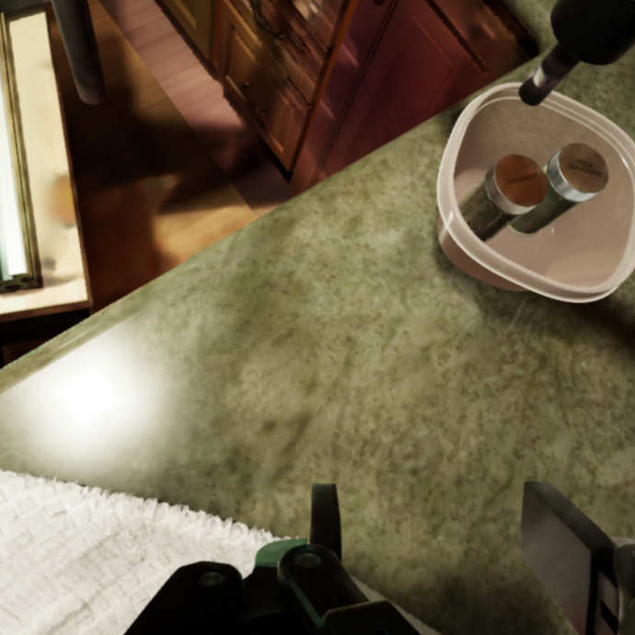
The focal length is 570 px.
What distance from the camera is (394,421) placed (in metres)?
0.447

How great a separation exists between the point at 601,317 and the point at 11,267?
533mm

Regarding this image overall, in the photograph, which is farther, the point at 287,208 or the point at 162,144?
the point at 162,144

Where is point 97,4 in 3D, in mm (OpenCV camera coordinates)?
(-607, -863, 1534)

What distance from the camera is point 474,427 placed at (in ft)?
1.510

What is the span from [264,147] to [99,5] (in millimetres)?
604

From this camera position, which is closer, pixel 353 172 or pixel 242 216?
pixel 353 172

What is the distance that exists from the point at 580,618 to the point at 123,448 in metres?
0.338

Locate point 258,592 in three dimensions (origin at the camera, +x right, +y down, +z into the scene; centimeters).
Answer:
(-1.1, 5.3, 11.0)

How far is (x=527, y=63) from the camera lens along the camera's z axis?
1.919 ft

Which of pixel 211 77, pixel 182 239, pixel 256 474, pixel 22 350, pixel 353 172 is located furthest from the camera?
pixel 211 77

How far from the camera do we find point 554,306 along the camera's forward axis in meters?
0.506

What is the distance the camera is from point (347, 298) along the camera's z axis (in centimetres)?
46.6

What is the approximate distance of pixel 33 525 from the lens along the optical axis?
0.353 m

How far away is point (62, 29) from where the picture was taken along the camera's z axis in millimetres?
536

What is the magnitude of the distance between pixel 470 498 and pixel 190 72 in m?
1.444

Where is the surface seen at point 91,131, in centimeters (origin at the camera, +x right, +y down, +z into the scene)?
(-58.0, -47.8, 143.5)

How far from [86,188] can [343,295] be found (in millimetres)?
1143

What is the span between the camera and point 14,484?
1.166 ft

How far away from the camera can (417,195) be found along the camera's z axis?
50.6 centimetres

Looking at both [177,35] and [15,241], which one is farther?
[177,35]

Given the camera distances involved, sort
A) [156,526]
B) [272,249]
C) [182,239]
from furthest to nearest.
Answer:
[182,239] > [272,249] > [156,526]

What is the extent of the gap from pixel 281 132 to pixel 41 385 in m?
1.026
